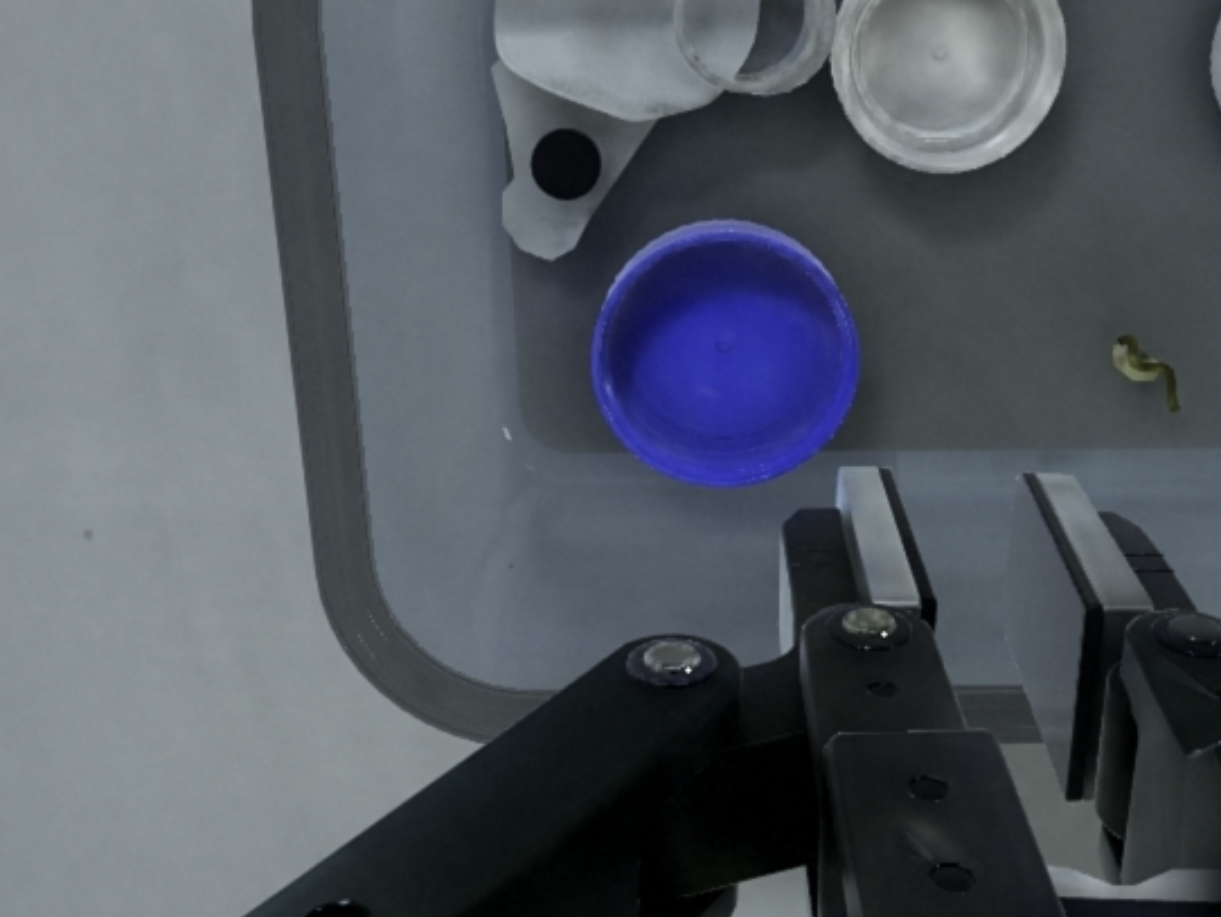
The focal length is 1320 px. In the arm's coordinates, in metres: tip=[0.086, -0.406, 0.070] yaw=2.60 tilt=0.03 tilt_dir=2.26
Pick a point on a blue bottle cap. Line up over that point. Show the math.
Blue bottle cap: pixel (735, 361)
Going straight down, the gripper lands at: (887, 403)
Gap right in the picture ≈ -0.025 m
Gap up in the picture ≈ 0.008 m
Picture right, in the arm's axes = (cos(yaw), sin(yaw)) = (cos(2.60), sin(2.60)) = (-0.857, 0.516)
Picture up, in the arm's axes = (-sin(yaw), cos(yaw)) = (-0.516, -0.857)
Move = gap right × picture right + gap up × picture up = -0.025 × (-0.857, 0.516) + 0.008 × (-0.516, -0.857) = (0.017, -0.020) m
Goal = tip + move = (0.086, -0.406) + (0.017, -0.020) = (0.103, -0.426) m
Length of the move = √(0.017² + (-0.020)²) = 0.026 m
Lined up already (within 0.02 m)? 0.026 ≥ 0.02, so no
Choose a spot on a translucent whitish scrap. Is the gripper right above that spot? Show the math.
Translucent whitish scrap: pixel (694, 7)
Going straight down, the gripper lands at: (887, 403)
Gap right in the picture ≈ -0.031 m
Gap up in the picture ≈ 0.062 m
Picture right, in the arm's axes = (cos(yaw), sin(yaw)) = (cos(2.60), sin(2.60)) = (-0.857, 0.516)
Picture up, in the arm's axes = (-sin(yaw), cos(yaw)) = (-0.516, -0.857)
Move = gap right × picture right + gap up × picture up = -0.031 × (-0.857, 0.516) + 0.062 × (-0.516, -0.857) = (-0.005, -0.069) m
Goal = tip + move = (0.086, -0.406) + (-0.005, -0.069) = (0.081, -0.475) m
Length of the move = √((-0.005)² + (-0.069)²) = 0.069 m
Lined up (within 0.02 m)? 0.069 ≥ 0.02, so no
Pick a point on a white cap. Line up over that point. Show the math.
White cap: pixel (965, 21)
Going straight down, the gripper lands at: (887, 403)
Gap right in the picture ≈ 0.007 m
Gap up in the picture ≈ 0.059 m
Picture right, in the arm's axes = (cos(yaw), sin(yaw)) = (cos(2.60), sin(2.60)) = (-0.857, 0.516)
Picture up, in the arm's axes = (-sin(yaw), cos(yaw)) = (-0.516, -0.857)
Move = gap right × picture right + gap up × picture up = 0.007 × (-0.857, 0.516) + 0.059 × (-0.516, -0.857) = (-0.036, -0.047) m
Goal = tip + move = (0.086, -0.406) + (-0.036, -0.047) = (0.050, -0.453) m
Length of the move = √((-0.036)² + (-0.047)²) = 0.059 m
Lined up already (within 0.02 m)? 0.059 ≥ 0.02, so no
